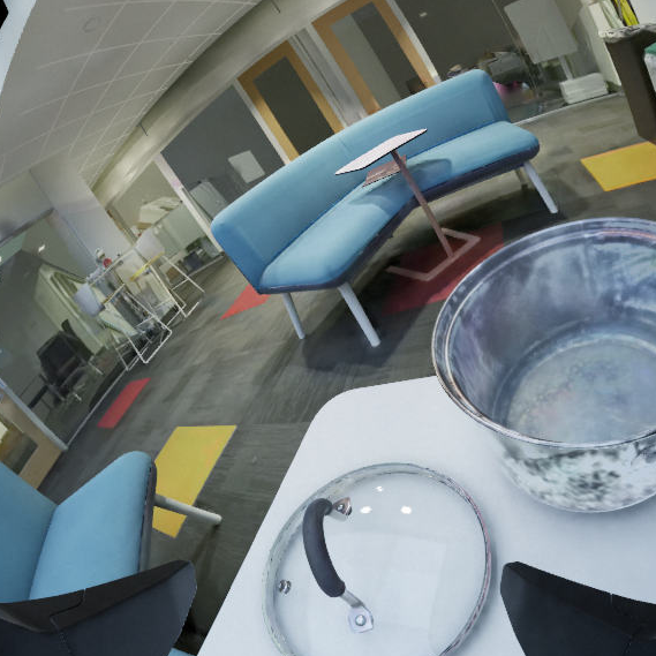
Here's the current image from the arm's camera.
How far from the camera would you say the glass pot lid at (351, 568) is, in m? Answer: 0.192 m.
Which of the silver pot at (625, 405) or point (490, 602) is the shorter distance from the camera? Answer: Point (490, 602).
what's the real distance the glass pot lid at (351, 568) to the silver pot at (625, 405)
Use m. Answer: 0.205 m.
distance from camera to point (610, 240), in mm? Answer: 194 mm.
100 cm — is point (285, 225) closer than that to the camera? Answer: No.
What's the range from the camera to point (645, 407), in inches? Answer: 6.9 in.
